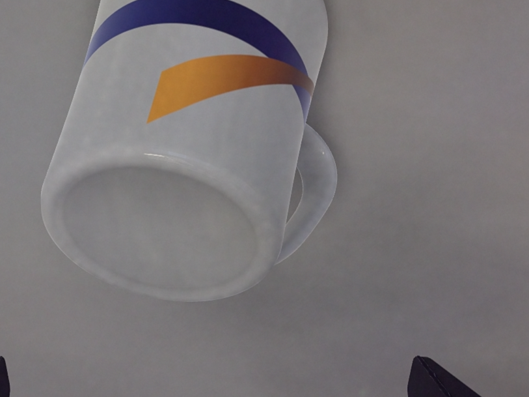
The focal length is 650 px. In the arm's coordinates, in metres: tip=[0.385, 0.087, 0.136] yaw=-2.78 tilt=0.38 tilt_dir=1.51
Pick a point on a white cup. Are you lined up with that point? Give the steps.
White cup: pixel (181, 62)
Going straight down, the gripper lands at: (233, 223)
Gap right in the image ≈ -0.019 m
Gap up in the image ≈ 0.026 m
Image right, in the arm's axes = (cos(yaw), sin(yaw)) = (cos(-2.78), sin(-2.78)) = (-0.935, -0.354)
Image up, in the arm's axes = (-sin(yaw), cos(yaw)) = (0.354, -0.935)
Move = gap right × image right + gap up × image up = -0.019 × (-0.935, -0.354) + 0.026 × (0.354, -0.935) = (0.027, -0.018) m
New position = tip + move = (0.385, 0.087) + (0.027, -0.018) = (0.412, 0.069) m
Distance to move = √(0.027² + (-0.018)²) = 0.032 m
Lined up (within 0.02 m)? 0.032 ≥ 0.02, so no
